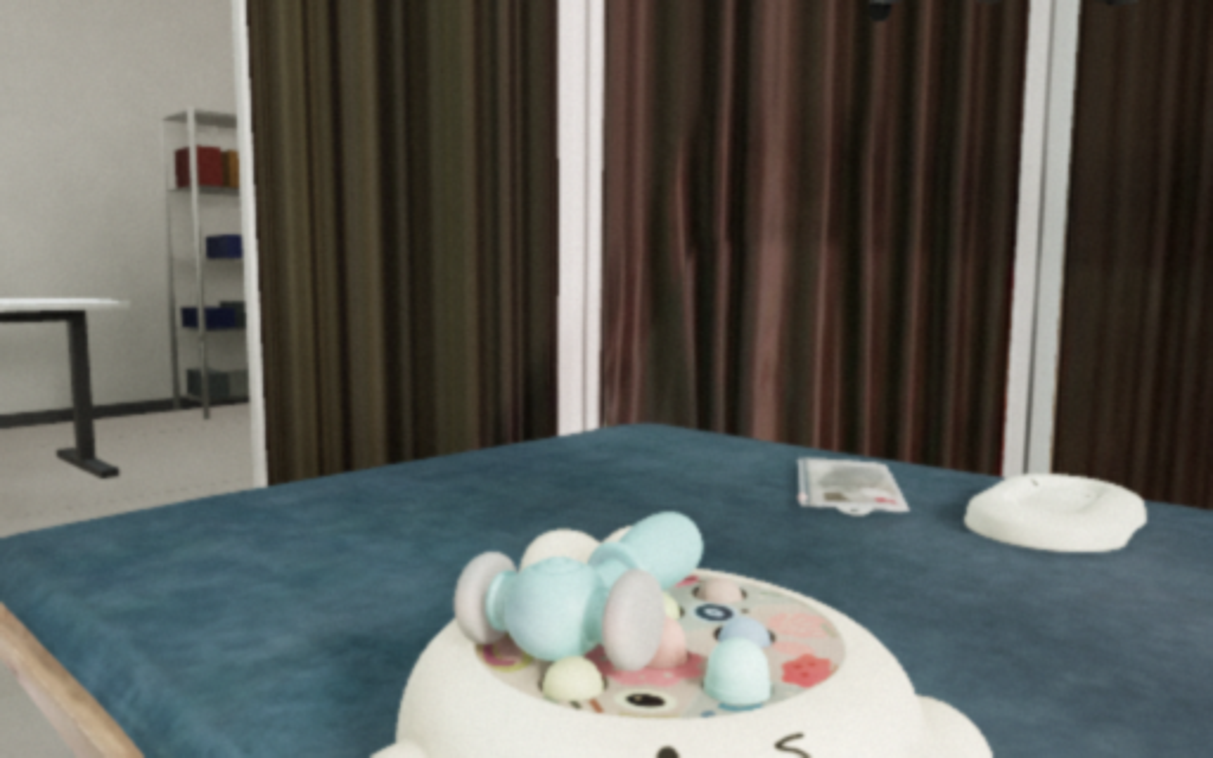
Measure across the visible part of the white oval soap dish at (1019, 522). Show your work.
Physical size: about 13.3 cm
Edge pixels: (969, 503), (1146, 522)
Apparent size = sqrt((1146 - 969)^2 + (522 - 503)^2) = 178 px
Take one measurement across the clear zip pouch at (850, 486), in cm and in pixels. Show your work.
Physical size: about 8.6 cm
Edge pixels: (798, 486), (897, 486)
Apparent size = 897 - 798 = 99 px
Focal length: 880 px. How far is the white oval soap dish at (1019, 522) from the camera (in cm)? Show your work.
Distance from the camera = focal length * physical size / apparent size = 880 * 13.3 / 178 = 65.8 cm
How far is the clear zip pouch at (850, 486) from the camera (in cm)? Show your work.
Distance from the camera = focal length * physical size / apparent size = 880 * 8.6 / 99 = 76.4 cm
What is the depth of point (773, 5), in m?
1.015
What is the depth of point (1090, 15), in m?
0.898
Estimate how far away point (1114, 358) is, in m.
0.896
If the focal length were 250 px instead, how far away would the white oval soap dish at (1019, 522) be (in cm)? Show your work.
Distance from the camera = focal length * physical size / apparent size = 250 * 13.3 / 178 = 18.7 cm
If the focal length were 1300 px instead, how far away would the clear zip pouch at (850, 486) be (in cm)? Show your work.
Distance from the camera = focal length * physical size / apparent size = 1300 * 8.6 / 99 = 112.9 cm
